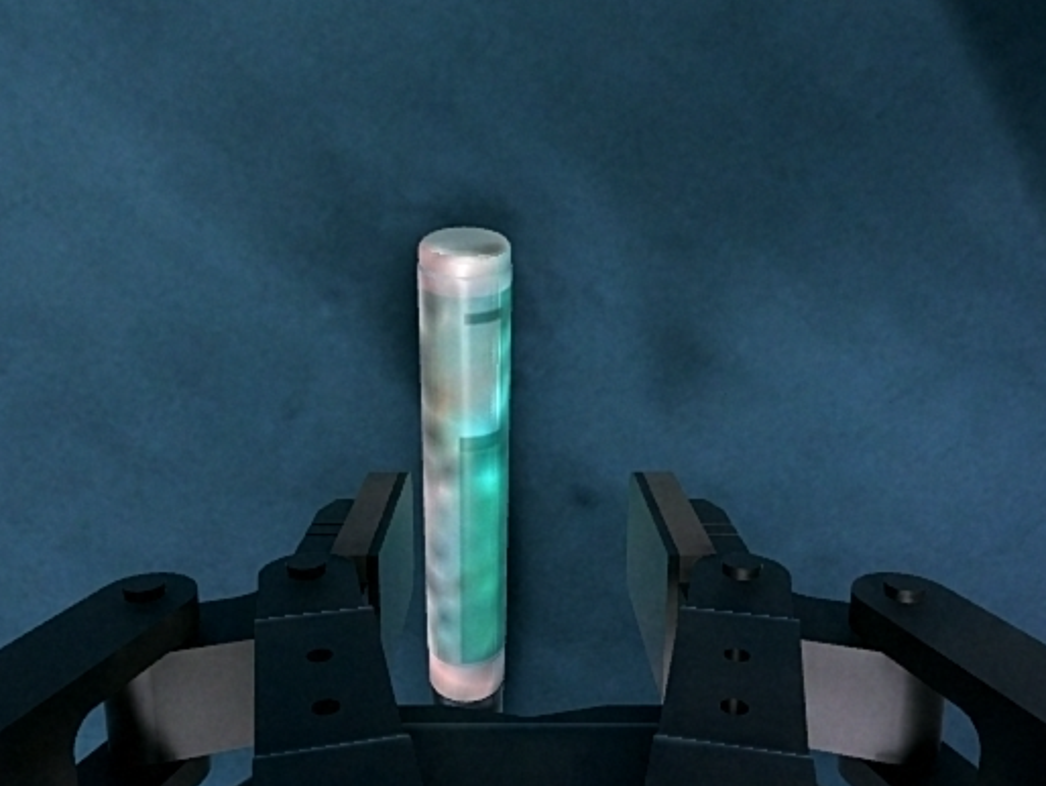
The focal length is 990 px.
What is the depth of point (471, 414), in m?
0.180
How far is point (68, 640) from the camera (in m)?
0.106
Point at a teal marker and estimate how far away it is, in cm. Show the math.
Location: (479, 581)
Endpoints: (423, 465), (508, 465)
Size in pixels = 508 − 423 = 85 px
True size ≈ 1.6 cm
Depth = focal length × true size ÷ size in pixels = 990 × 1.6 ÷ 85 = 18.6 cm
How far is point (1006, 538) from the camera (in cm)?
21.7
